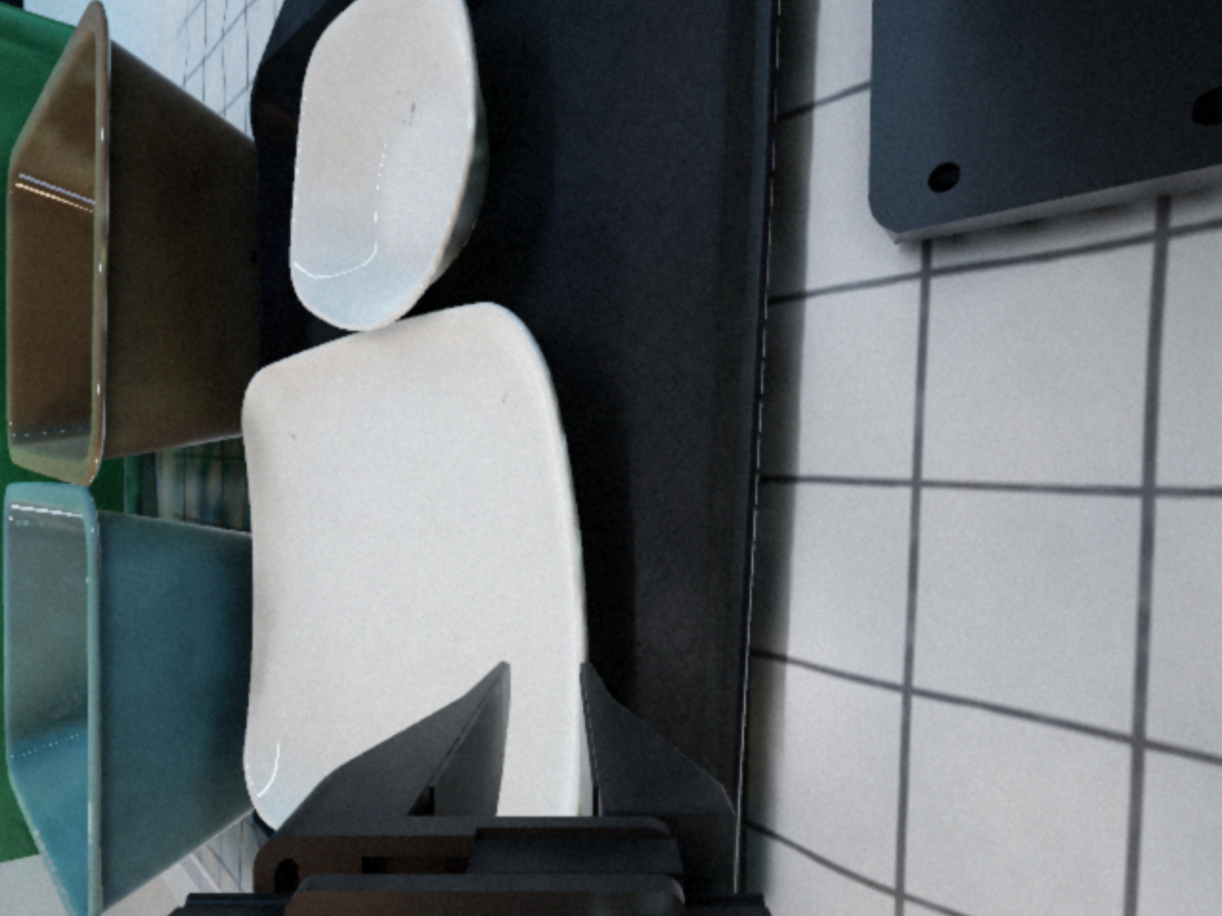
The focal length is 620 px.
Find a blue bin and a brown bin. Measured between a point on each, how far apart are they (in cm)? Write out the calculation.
Blue bin: at (102, 785), depth ≈ 29.8 cm
Brown bin: at (117, 192), depth ≈ 29.3 cm
Difference across the image ≈ 28.1 cm
Depth difference = 29.8 - 29.3 = 0.5 cm
Straight-line distance = √(difference across the image² + depth difference²) = √(28.1² + 0.5²) = 28.1 cm
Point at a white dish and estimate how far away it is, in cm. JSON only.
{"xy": [408, 197], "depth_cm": 26.6}
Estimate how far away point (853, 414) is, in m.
0.153
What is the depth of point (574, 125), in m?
0.208
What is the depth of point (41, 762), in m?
0.471
